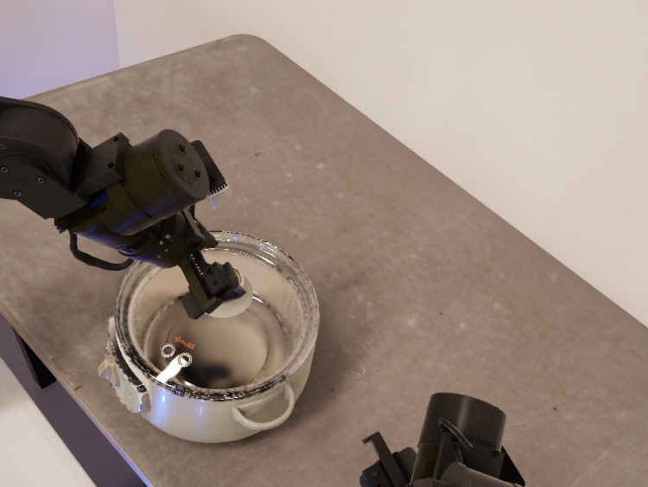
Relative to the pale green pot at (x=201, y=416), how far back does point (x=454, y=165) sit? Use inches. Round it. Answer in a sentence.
The camera's distance to point (x=454, y=165) is greater than its distance to the pale green pot at (x=201, y=416) by 19 in.
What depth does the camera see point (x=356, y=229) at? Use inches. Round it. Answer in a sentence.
From the viewpoint of this photo, point (x=356, y=229) is 40 in away.
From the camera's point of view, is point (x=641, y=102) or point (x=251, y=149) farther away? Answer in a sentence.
Out of point (x=251, y=149) and point (x=641, y=102), the one further from the camera is point (x=251, y=149).
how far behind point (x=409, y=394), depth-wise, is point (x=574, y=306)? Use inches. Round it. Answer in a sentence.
The depth gap between point (x=409, y=394) and the farther point (x=574, y=306) is 7 in.
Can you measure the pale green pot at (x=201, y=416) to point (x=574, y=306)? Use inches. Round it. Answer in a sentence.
The distance separating the pale green pot at (x=201, y=416) and point (x=574, y=306) is roughly 27 in.
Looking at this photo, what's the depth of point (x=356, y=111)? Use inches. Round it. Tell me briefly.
Looking through the camera, point (x=356, y=111) is about 49 in away.
